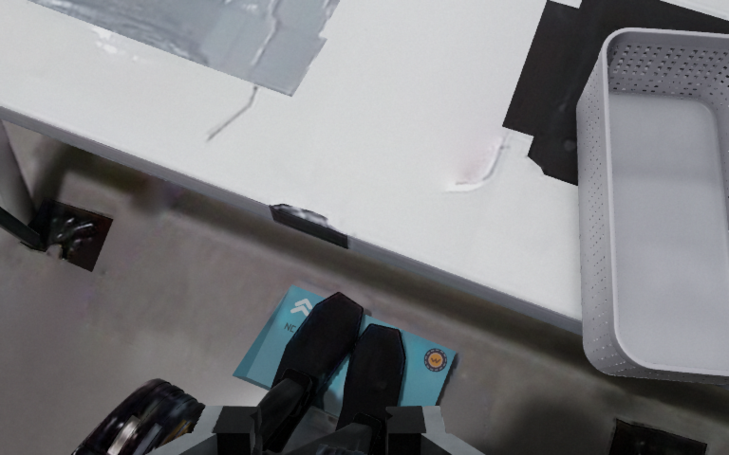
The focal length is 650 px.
What is the depth value of the point at (26,282)?
1106mm or so.
Give me the depth of the point at (167,289).
I'd say 1103mm.
Is the point at (356,154) farther from the camera than the point at (47,228)? Reply YES or NO.
NO
